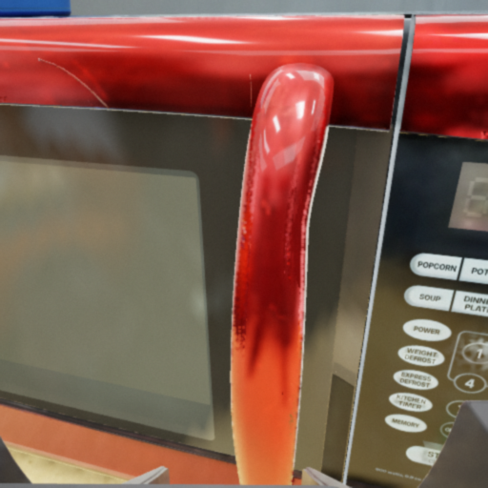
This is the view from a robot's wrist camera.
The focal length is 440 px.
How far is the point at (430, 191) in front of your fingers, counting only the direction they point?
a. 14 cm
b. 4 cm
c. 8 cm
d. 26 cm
b. 4 cm
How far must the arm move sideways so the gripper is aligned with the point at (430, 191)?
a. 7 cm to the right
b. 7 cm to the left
a. 7 cm to the right
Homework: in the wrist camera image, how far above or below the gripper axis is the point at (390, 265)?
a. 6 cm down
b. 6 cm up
b. 6 cm up
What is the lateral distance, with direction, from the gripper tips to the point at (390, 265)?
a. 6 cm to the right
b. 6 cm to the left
a. 6 cm to the right
